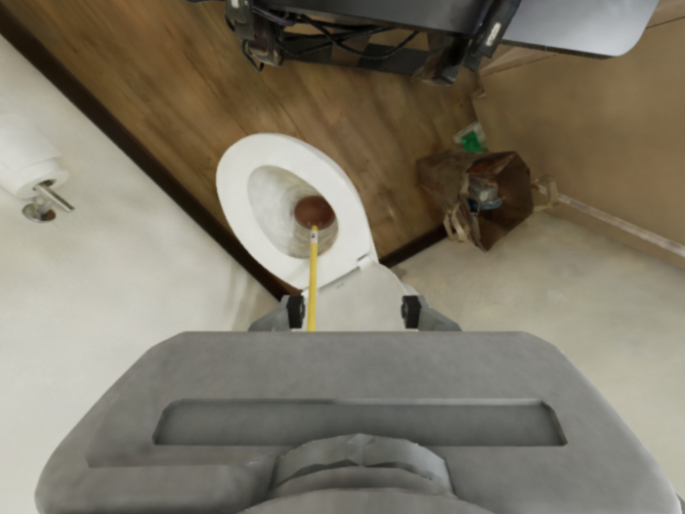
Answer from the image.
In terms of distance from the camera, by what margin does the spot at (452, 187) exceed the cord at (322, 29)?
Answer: around 18.1 inches
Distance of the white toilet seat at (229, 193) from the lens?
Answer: around 24.7 inches
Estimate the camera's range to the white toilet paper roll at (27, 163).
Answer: around 20.1 inches
